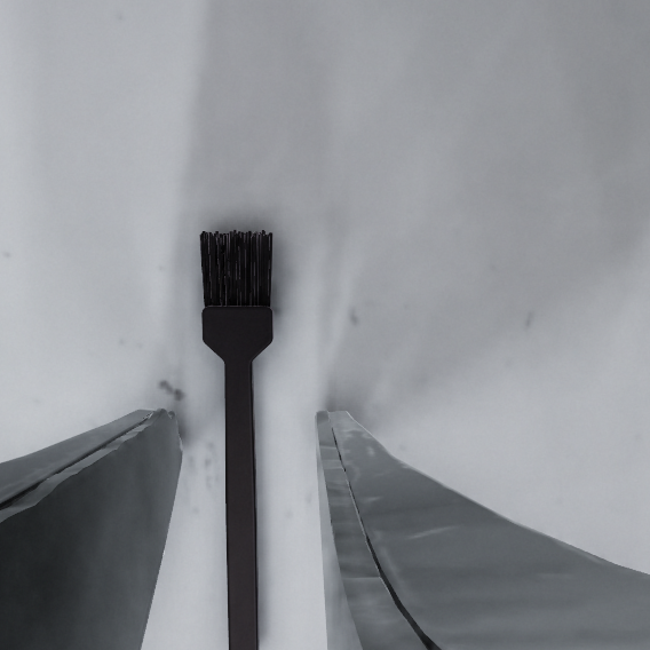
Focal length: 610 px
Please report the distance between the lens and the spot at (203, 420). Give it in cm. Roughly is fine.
11
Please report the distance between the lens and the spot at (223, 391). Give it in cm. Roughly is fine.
11
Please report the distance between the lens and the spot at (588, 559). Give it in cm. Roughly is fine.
4
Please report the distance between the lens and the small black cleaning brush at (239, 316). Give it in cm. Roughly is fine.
10
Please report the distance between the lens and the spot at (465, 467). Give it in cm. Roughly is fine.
11
